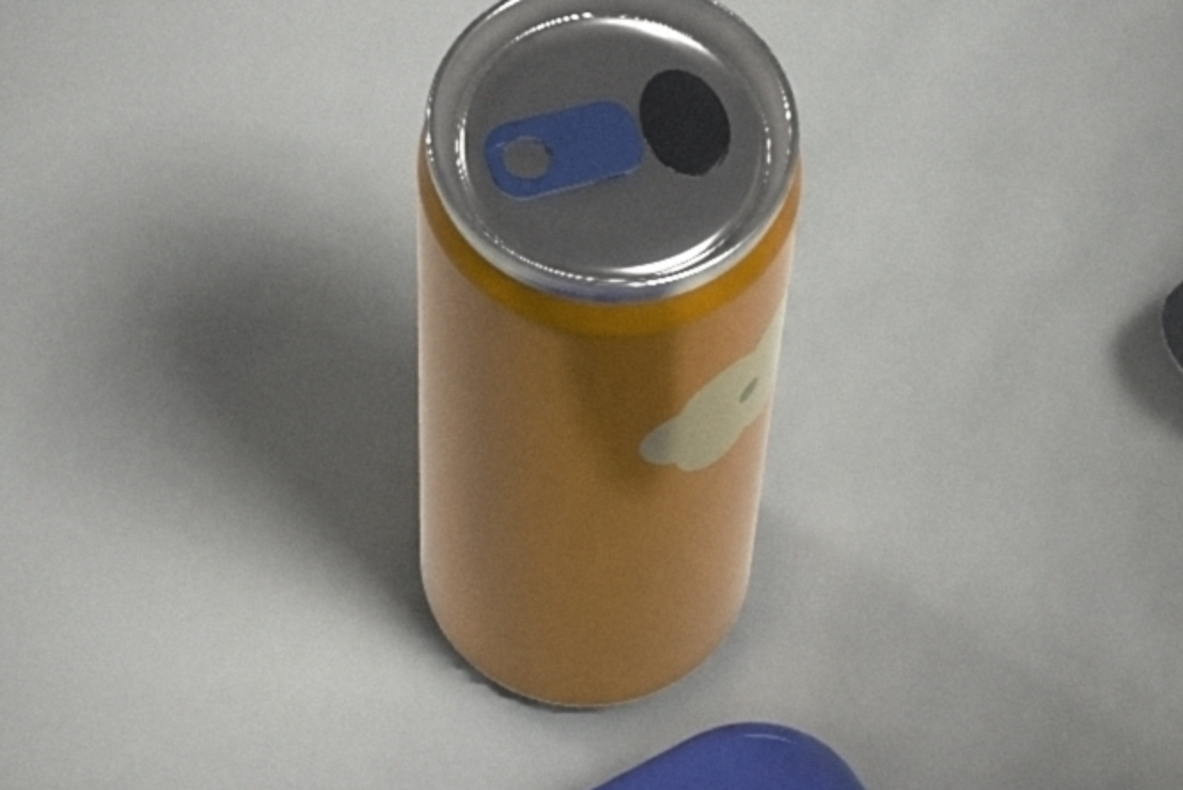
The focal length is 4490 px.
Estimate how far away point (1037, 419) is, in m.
0.816
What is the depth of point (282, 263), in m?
0.817
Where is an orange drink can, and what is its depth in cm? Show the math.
Location: (620, 312)
Opposite edges: (419, 338), (779, 338)
Size in pixels = 779 − 419 = 360 px
Real size ≈ 5.6 cm
Distance = focal length × real size ÷ size in pixels = 4490 × 5.6 ÷ 360 = 69.8 cm
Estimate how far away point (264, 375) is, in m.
0.806
